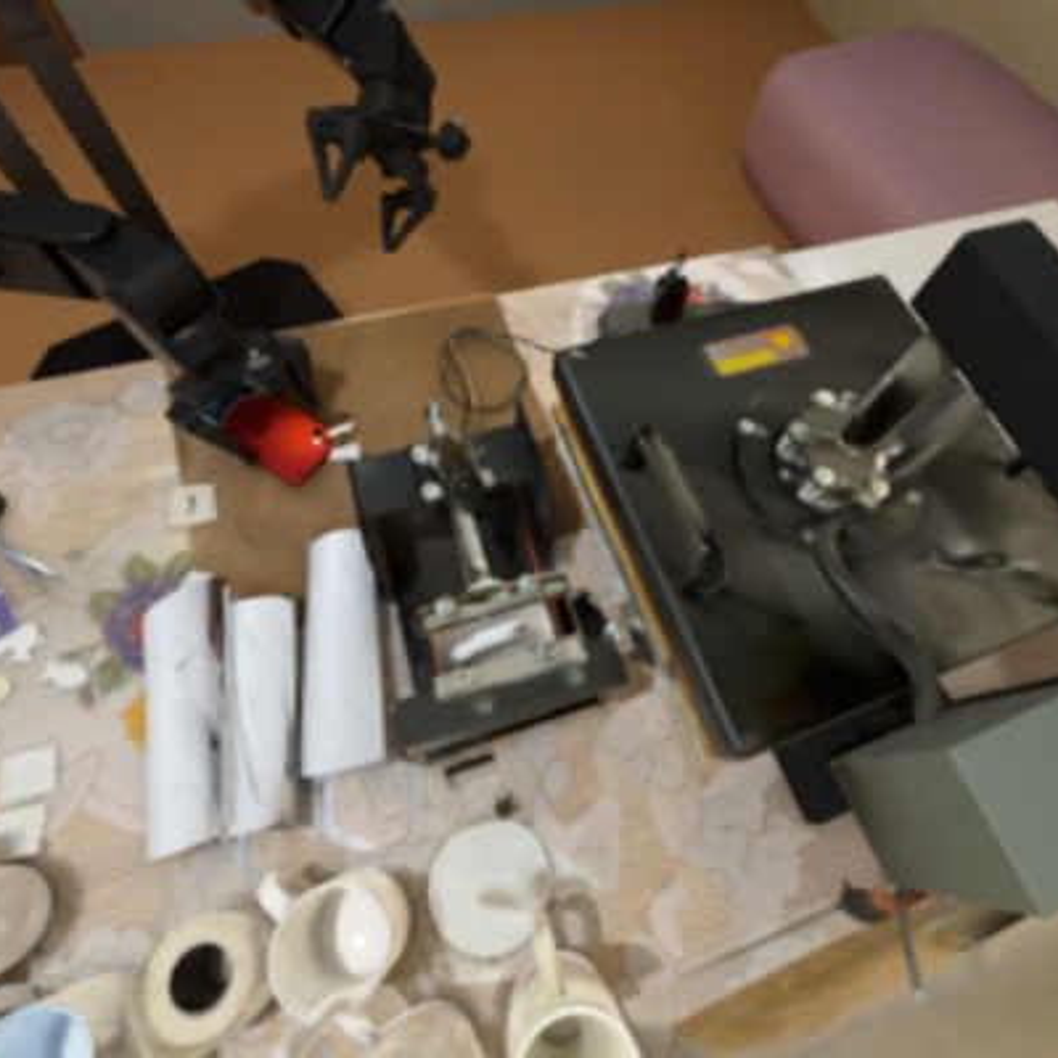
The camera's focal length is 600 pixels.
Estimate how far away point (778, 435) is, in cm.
53.8
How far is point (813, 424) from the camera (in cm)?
50.4
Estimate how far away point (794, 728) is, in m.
0.441
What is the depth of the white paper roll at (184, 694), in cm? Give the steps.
Real span ≈ 22.1 cm
Edge pixels: (183, 587), (186, 848)
Span in the image = √((186 - 183)² + (848 - 587)²) = 261 px
Depth = focal length × real span / span in the image = 600 × 22.1 / 261 = 50.8 cm
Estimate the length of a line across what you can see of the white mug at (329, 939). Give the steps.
Real span ≈ 9.6 cm
Edge pixels: (270, 946), (406, 931)
Span in the image = √((406 - 270)² + (946 - 931)²) = 137 px
